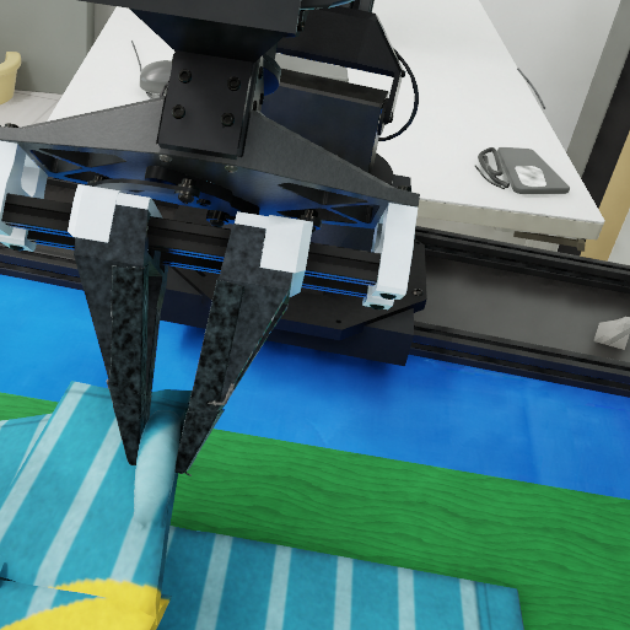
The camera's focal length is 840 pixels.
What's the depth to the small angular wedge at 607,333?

71.9 cm or so.

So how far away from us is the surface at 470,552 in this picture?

It's about 37.5 cm away.

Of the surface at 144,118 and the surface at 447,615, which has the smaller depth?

The surface at 144,118, I think.

